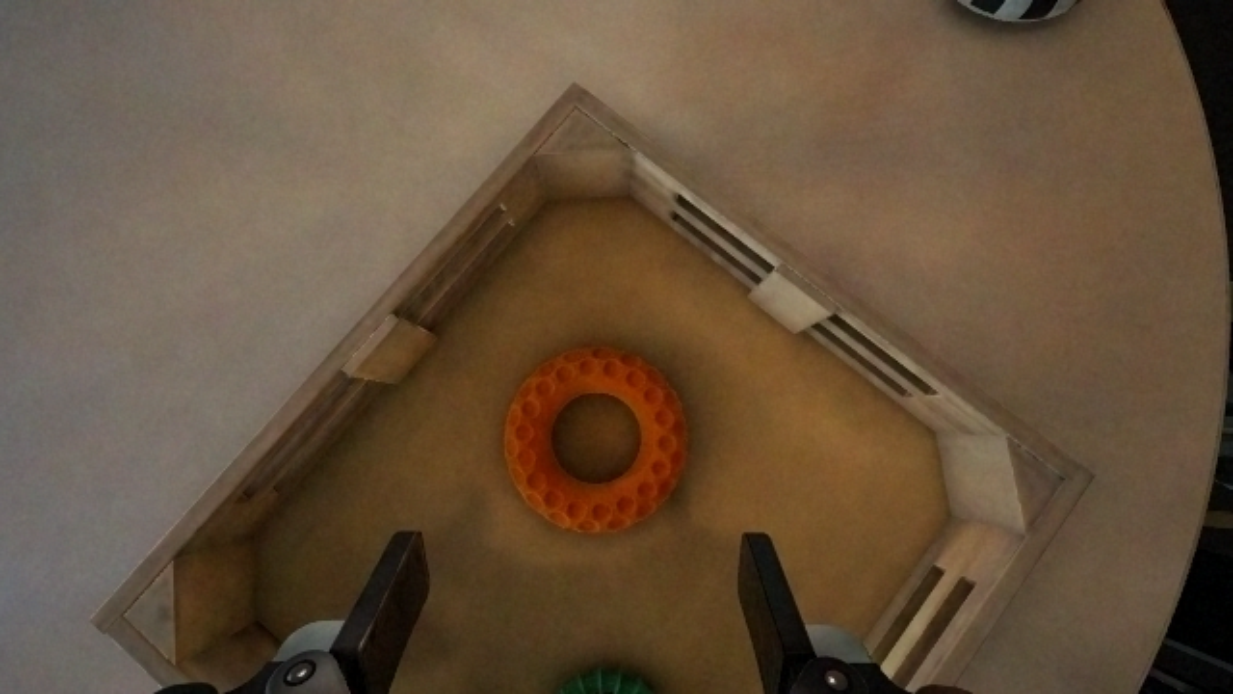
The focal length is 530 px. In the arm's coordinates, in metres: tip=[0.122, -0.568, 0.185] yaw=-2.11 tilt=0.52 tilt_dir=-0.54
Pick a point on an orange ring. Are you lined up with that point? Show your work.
Orange ring: pixel (600, 504)
Spot straight below the gripper: (597, 490)
Gap right in the picture ~ 0.001 m
Gap up in the picture ~ -0.005 m
Picture right, in the arm's axes = (cos(yaw), sin(yaw)) = (cos(-2.11), sin(-2.11)) = (-0.513, -0.858)
Picture up, in the arm's axes = (-sin(yaw), cos(yaw)) = (0.858, -0.513)
Move = gap right * picture right + gap up * picture up = 0.001 * (-0.513, -0.858) + (-0.005) * (0.858, -0.513) = (-0.005, 0.002) m
New position = tip + move = (0.122, -0.568) + (-0.005, 0.002) = (0.117, -0.566) m
Distance to move = sqrt((-0.005)**2 + 0.002**2) = 0.005 m
Lined up (within 0.02 m)? 0.005 < 0.02, so yes
